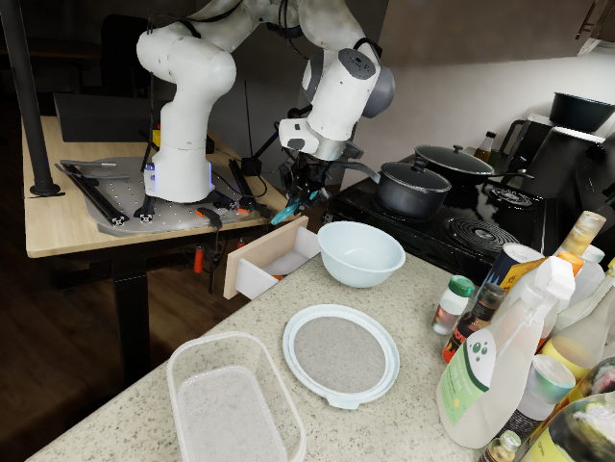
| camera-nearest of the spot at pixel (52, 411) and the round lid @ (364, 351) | The round lid @ (364, 351). |
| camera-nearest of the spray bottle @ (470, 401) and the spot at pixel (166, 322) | The spray bottle @ (470, 401). |
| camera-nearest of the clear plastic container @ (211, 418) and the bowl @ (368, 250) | The clear plastic container. |
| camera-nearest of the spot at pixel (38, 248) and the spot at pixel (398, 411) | The spot at pixel (398, 411). |
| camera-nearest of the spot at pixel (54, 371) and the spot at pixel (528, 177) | The spot at pixel (528, 177). |
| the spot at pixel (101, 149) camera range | 46.7 in. |
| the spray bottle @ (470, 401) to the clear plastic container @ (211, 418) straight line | 12.7 in. |
